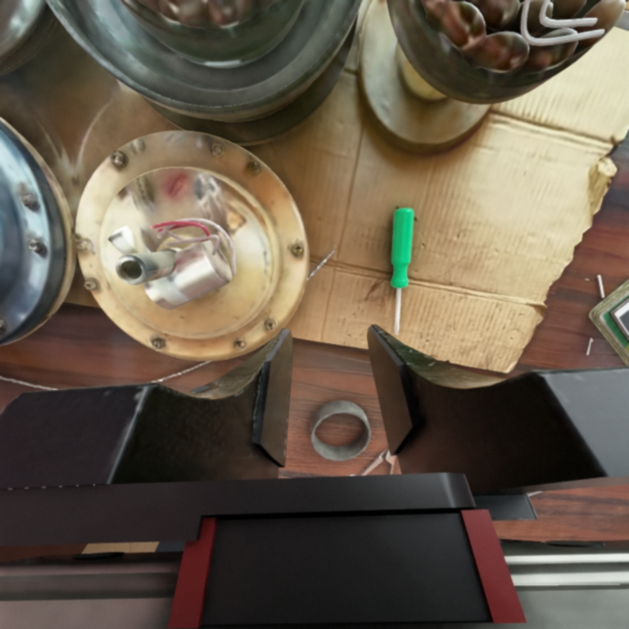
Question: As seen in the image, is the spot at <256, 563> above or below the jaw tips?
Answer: below

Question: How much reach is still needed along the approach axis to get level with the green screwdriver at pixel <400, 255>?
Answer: approx. 111 millimetres

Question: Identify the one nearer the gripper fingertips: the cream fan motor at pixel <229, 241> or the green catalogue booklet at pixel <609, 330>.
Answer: the cream fan motor

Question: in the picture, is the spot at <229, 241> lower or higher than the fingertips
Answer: higher

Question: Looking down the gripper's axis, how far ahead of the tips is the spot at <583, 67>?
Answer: approx. 225 millimetres

